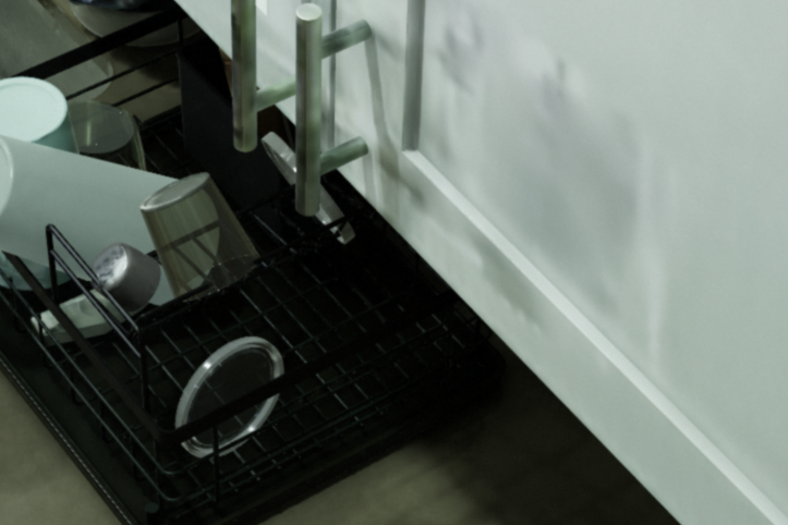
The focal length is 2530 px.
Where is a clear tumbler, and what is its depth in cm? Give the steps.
Position in the image: (201, 220)
Endpoints: (158, 255), (235, 216)
Span in pixels = sqrt((235 - 158)^2 + (255 - 216)^2) = 86 px
True span: about 5.3 cm
Distance from the camera = focal length * true span / span in pixels = 2530 * 5.3 / 86 = 155.9 cm
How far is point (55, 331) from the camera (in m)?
1.742
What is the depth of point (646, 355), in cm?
110.0
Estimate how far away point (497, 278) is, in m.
1.175
